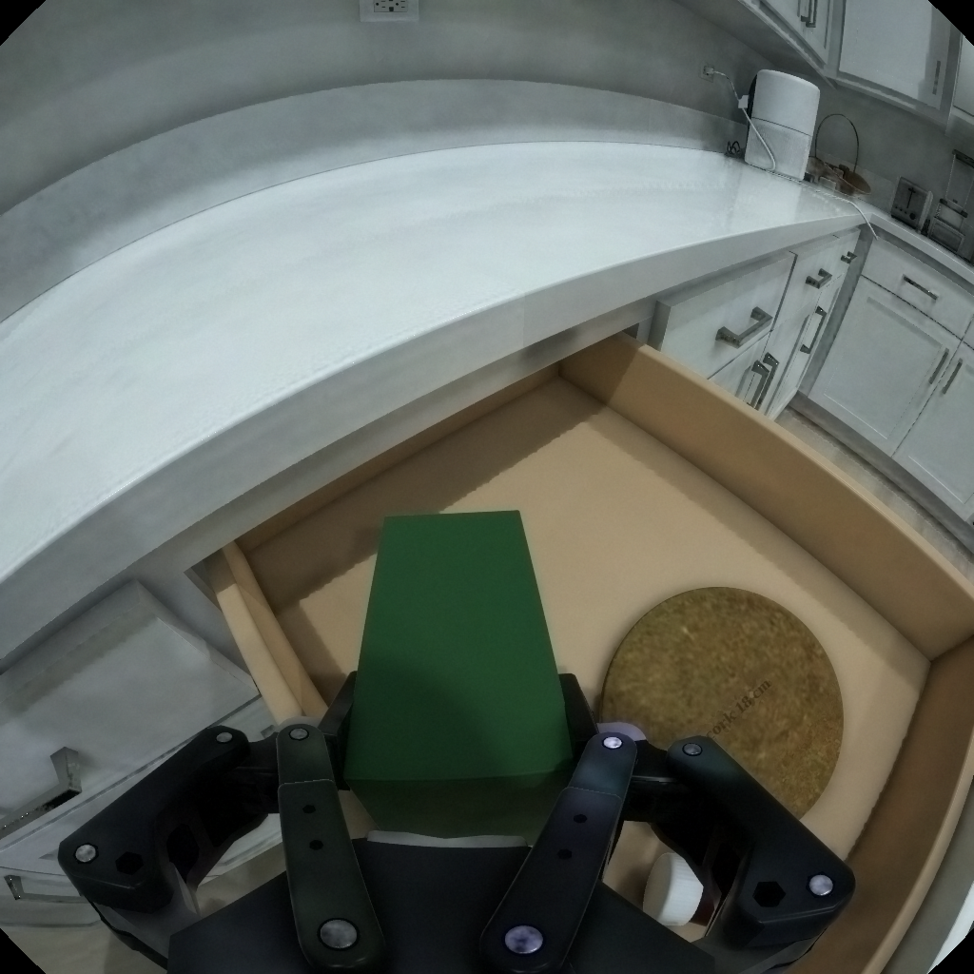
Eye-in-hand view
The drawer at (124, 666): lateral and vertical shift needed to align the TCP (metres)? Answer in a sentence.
The horizontal and vertical correction to target the drawer at (124, 666) is 0.209 m left and 0.042 m down.
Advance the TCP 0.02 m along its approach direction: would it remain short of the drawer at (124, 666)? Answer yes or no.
Yes
